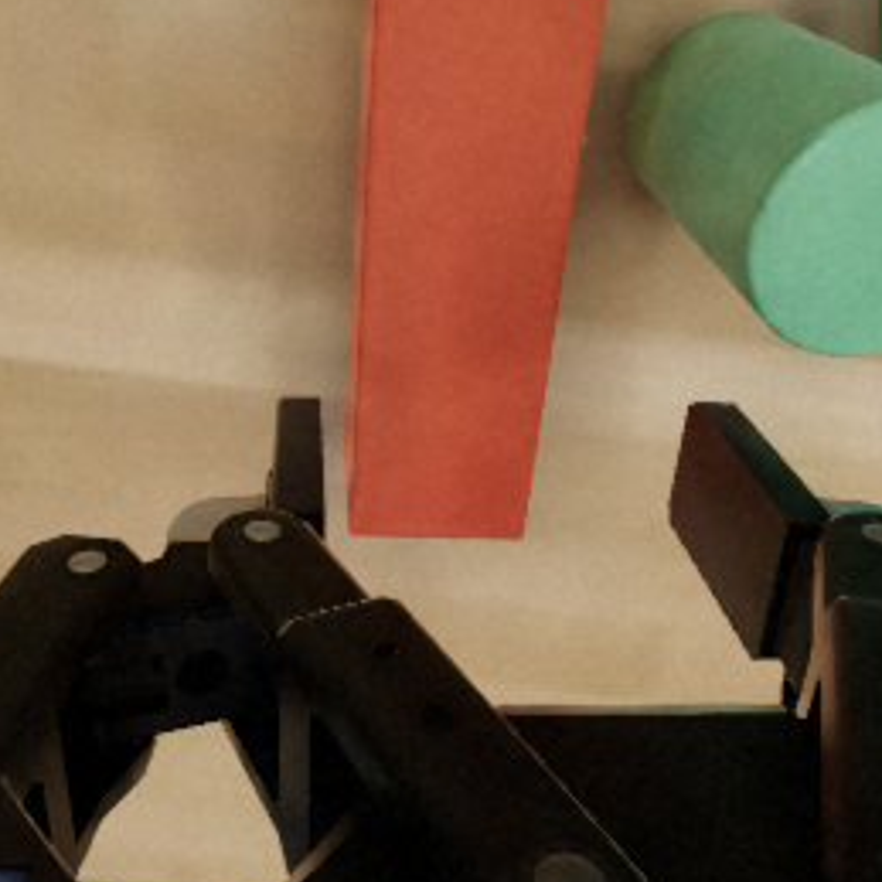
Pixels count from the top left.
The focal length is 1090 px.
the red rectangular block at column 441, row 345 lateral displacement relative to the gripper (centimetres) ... 0.5 left
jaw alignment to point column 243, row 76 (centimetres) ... 4.1 left / 4.4 up
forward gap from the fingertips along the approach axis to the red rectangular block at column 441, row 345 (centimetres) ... 3.6
